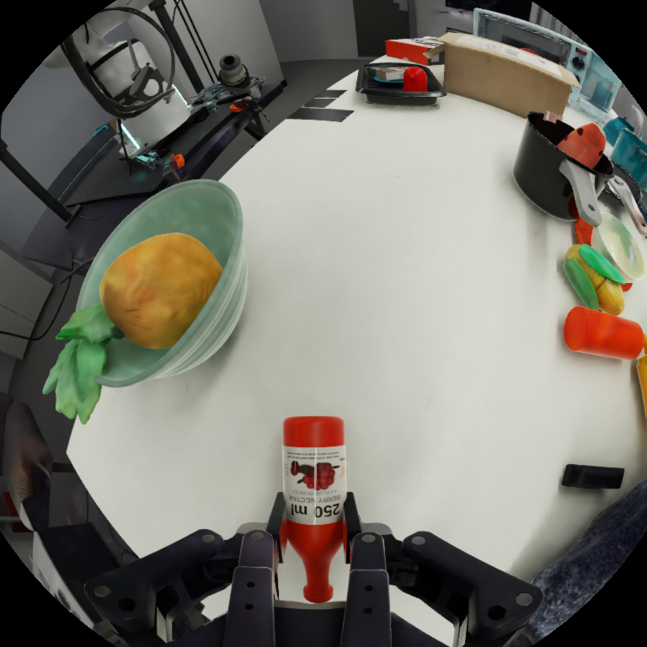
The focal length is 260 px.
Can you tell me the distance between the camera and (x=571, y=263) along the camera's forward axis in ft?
0.524

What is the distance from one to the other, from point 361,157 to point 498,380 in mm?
277

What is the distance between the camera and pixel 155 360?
0.613 ft

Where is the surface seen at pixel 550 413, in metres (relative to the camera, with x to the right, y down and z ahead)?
(0.174, 0.069, 0.142)

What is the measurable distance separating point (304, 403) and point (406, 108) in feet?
1.485

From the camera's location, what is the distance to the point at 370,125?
303mm

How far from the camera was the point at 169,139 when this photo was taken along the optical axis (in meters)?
0.405

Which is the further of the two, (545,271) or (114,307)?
(545,271)

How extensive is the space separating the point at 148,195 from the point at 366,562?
0.494 meters

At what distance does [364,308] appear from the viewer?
20.1cm

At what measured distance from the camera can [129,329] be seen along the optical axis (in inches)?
5.25

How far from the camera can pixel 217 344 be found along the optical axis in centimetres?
16.7

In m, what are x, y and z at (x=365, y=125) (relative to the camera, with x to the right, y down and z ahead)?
(0.060, -0.287, 0.305)

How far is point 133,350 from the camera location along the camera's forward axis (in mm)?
183

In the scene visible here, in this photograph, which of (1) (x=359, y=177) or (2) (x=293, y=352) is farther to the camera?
(1) (x=359, y=177)

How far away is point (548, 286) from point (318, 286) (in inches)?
8.32

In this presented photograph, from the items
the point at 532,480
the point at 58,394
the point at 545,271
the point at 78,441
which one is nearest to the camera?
the point at 58,394
